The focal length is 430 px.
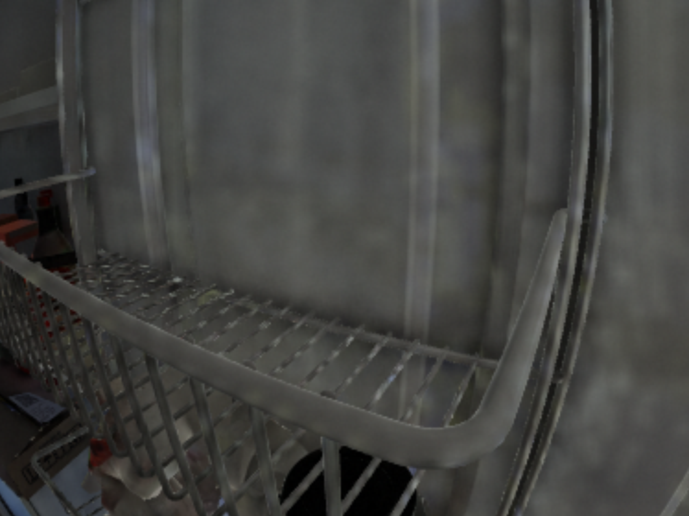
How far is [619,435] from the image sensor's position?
14.7 centimetres

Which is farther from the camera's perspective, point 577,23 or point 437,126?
point 437,126

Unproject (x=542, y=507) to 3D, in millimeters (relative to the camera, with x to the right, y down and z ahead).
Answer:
(98, 126, 176)

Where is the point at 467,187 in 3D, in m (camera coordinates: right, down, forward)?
(0.047, -0.027, 0.161)

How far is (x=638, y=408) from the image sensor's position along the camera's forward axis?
140mm

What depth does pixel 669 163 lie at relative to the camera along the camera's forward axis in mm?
112

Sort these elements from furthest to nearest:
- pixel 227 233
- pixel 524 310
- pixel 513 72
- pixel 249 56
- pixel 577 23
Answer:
pixel 227 233 > pixel 249 56 > pixel 513 72 > pixel 577 23 > pixel 524 310

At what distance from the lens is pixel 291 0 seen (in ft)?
0.54

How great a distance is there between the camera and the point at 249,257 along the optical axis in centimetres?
22.2

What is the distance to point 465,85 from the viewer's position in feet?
0.49

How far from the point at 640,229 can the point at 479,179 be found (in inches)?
2.49

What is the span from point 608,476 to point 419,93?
7.34 inches

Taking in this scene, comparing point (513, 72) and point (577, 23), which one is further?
point (513, 72)

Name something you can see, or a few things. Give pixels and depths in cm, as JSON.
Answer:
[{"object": "door", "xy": [413, 201], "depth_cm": 16.9}]

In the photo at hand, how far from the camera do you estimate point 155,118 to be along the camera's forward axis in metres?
0.24

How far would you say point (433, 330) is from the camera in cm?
18.7

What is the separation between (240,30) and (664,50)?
0.587 feet

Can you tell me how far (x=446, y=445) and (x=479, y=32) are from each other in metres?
0.15
